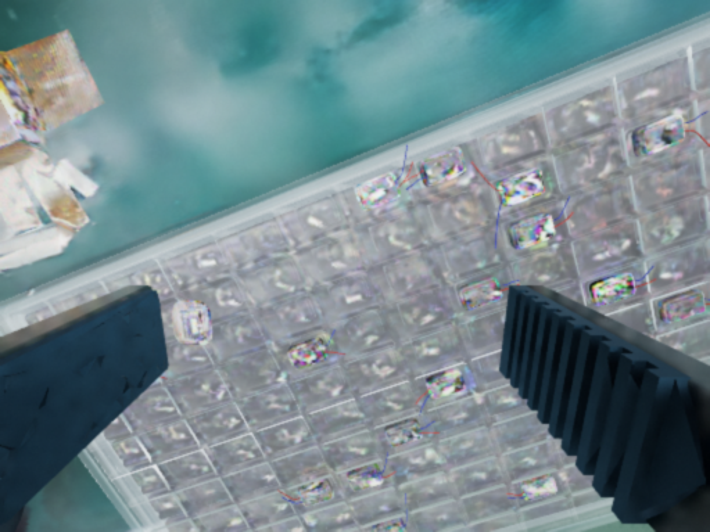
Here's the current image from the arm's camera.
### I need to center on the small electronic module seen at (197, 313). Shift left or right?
Left.

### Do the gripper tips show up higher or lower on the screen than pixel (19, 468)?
Higher.

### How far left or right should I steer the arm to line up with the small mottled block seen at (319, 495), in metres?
Left by 0.019 metres.

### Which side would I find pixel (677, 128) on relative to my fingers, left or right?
Right.

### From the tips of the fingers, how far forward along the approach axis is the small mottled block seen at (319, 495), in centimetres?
9.5 centimetres.

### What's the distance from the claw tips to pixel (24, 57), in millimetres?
237 millimetres.

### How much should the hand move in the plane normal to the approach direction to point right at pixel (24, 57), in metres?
Left by 0.176 metres; up by 0.106 metres.

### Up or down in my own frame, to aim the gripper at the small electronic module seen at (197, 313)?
Down.

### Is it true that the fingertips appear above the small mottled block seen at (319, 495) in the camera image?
Yes.

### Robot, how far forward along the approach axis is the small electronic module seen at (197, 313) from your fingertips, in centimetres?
9.3 centimetres.

